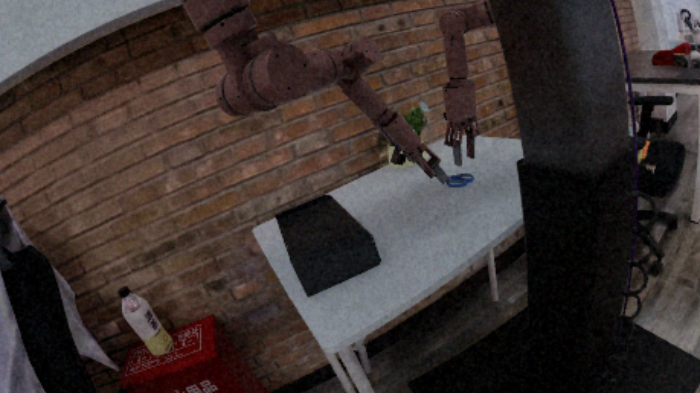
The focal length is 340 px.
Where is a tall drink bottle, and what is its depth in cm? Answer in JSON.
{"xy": [131, 311], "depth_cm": 74.7}
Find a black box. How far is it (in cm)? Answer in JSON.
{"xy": [311, 246], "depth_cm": 58.8}
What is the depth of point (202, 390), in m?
0.796
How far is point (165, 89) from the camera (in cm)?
84.2
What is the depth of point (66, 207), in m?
0.753
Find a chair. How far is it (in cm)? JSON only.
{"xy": [38, 349], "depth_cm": 54.8}
